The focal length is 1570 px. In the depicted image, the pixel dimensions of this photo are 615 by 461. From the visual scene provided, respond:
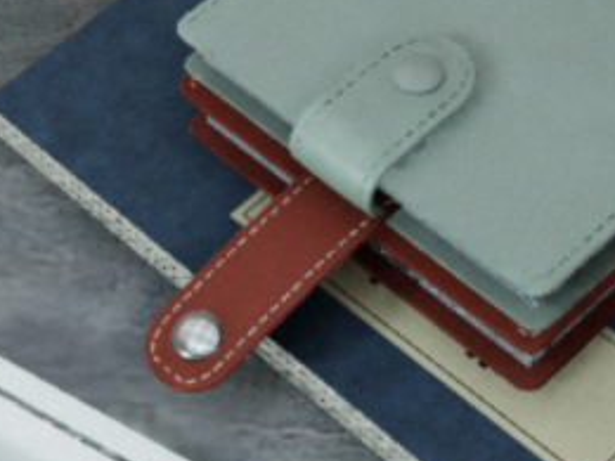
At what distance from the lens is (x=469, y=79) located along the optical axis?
1.041 feet

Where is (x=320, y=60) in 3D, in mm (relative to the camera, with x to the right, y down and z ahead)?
(3, -35, 327)

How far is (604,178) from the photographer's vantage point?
0.303 metres

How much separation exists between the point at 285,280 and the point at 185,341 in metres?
0.023

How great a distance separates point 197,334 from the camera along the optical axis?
308 mm

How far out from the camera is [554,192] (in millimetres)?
302

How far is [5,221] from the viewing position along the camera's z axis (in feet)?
1.199

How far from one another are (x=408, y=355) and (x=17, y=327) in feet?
0.293

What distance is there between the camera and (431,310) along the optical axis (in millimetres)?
322

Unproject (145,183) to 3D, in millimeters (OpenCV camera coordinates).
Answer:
(-36, -11, 351)

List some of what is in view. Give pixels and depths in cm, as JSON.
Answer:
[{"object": "green wallet", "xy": [483, 39], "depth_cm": 32.6}]

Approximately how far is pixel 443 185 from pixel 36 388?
0.105 meters

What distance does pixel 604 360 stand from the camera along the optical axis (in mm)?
315

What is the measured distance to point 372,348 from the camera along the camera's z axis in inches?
12.62
